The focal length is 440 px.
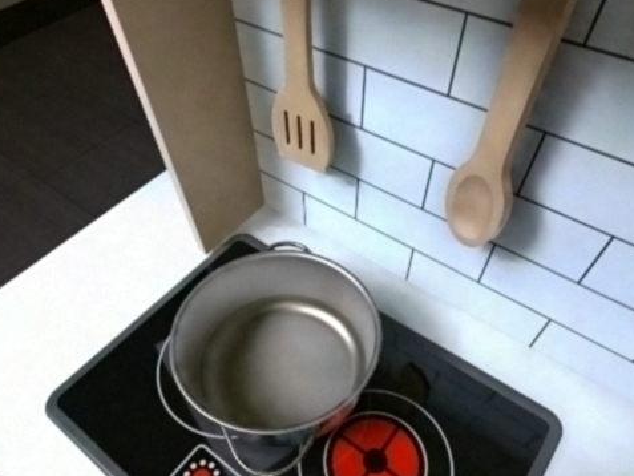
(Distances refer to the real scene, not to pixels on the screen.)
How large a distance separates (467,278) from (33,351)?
30.5cm

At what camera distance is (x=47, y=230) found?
117.8 cm

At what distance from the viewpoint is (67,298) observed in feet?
1.106

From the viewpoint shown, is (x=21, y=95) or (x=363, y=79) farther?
(x=21, y=95)

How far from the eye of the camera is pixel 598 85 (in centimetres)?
18.7

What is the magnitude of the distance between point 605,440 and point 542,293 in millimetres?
98

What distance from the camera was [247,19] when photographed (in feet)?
0.948

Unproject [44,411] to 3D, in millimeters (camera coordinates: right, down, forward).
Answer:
(-177, 116, 274)

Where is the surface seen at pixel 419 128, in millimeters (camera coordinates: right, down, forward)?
(56, -55, 253)

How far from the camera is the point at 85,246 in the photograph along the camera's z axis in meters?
0.373

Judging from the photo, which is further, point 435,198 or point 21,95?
point 21,95

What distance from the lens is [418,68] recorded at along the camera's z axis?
0.769ft

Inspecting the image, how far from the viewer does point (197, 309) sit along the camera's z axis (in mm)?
272

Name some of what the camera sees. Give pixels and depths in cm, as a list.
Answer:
- wooden spoon (477, 185): 22.3 cm
- silver pot (285, 339): 30.1 cm
- wooden slotted spatula (309, 119): 27.1 cm

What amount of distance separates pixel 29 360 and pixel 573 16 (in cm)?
36.1

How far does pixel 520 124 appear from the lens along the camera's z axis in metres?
0.189

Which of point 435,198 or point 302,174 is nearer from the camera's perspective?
point 435,198

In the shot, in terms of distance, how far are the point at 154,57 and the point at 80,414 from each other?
0.217 metres
